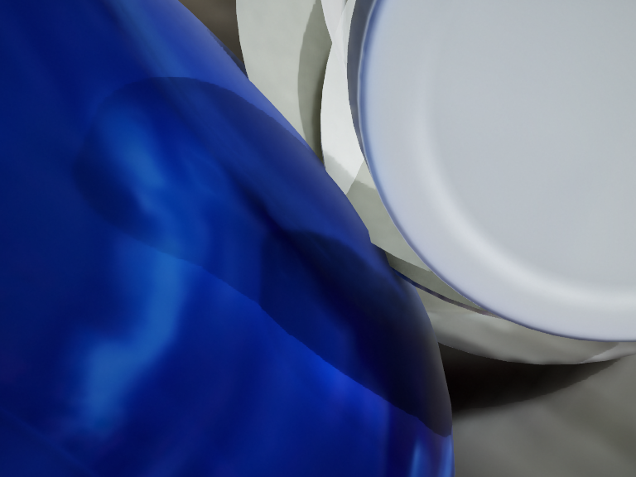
distance from camera to point <466, 190>: 30.5 centimetres
distance from camera to point <67, 310>: 34.9 centimetres
distance from camera to point <502, 96>: 29.6 centimetres
distance from camera to point <172, 136>: 35.9 centimetres
distance from camera to point <80, 89>: 36.7 centimetres
